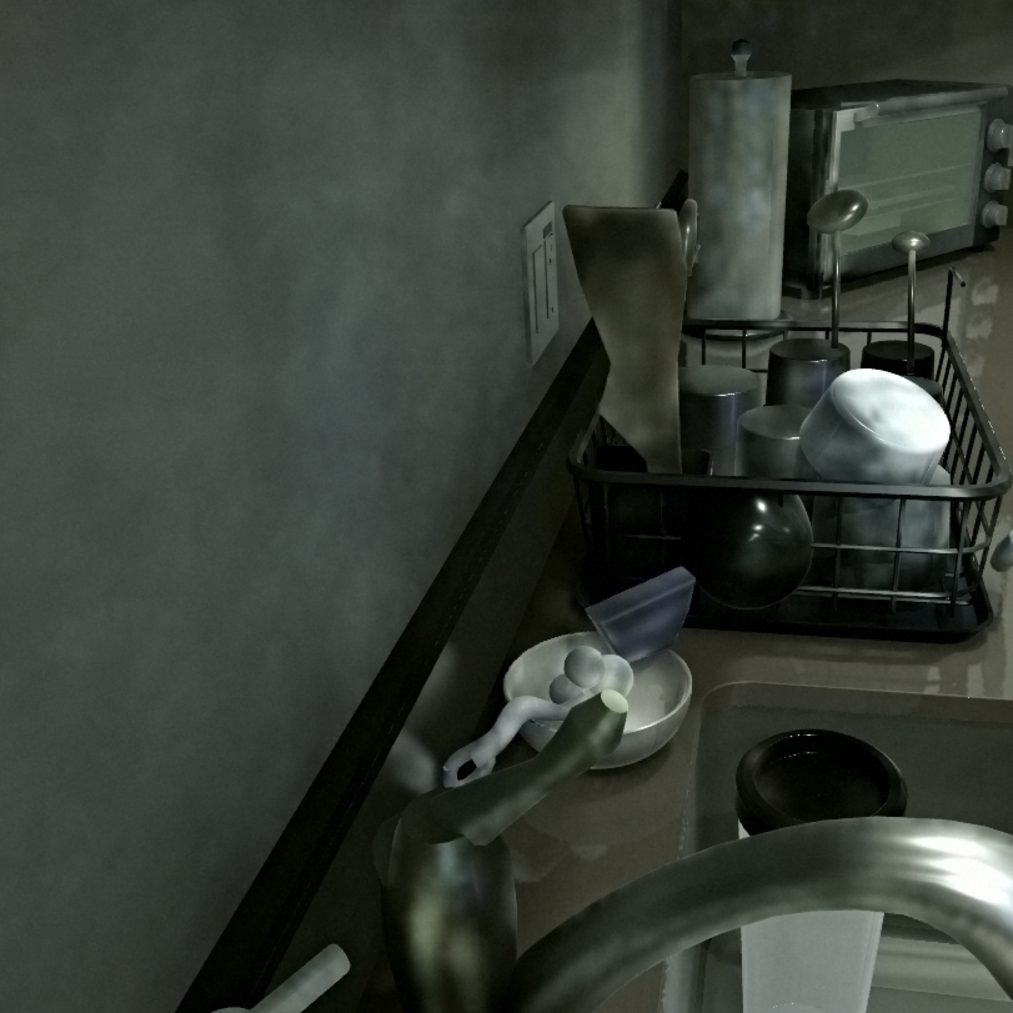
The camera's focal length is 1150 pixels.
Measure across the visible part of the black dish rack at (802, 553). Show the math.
Physical size ≈ 31.0 cm
Opposite edges: (584, 420), (986, 416)
Apparent size = sqrt((986 - 584)^2 + (420 - 416)^2) = 402 px
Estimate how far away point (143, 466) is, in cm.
37.2
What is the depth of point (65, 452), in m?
0.331
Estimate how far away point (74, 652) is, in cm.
34.0
